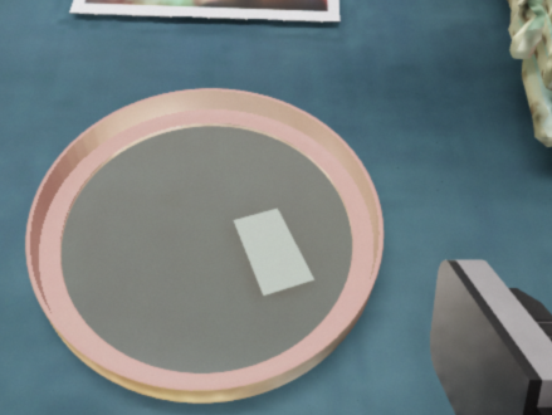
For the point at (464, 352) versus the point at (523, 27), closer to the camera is the point at (464, 352).
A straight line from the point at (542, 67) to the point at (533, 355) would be 113 mm long.
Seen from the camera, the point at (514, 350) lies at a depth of 85 mm.
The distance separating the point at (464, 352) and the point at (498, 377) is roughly 13 mm.
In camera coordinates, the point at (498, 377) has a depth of 88 mm.
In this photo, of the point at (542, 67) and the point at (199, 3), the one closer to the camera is the point at (542, 67).
